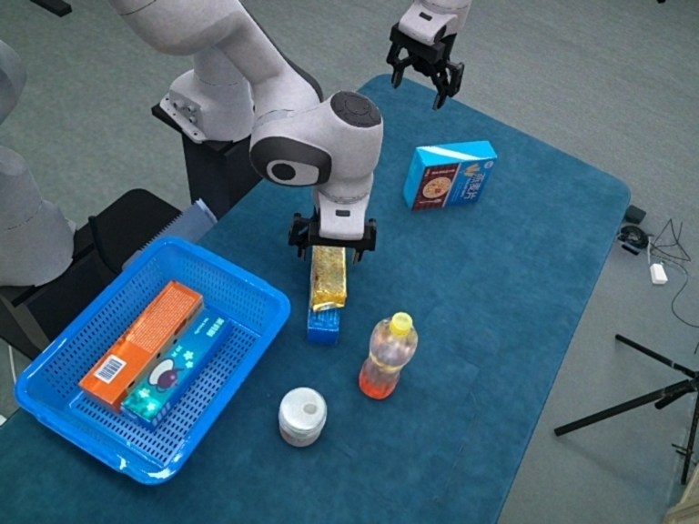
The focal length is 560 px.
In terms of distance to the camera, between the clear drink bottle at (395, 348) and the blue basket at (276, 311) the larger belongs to the blue basket.
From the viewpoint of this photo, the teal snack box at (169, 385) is 874 millimetres away.
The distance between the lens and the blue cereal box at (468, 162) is 1129 millimetres.
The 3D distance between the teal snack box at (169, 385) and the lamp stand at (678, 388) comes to 1431 millimetres.
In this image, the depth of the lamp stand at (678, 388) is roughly 1599 millimetres.
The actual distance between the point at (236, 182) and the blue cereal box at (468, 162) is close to 551 millimetres.
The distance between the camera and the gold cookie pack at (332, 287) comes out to 961 millimetres.
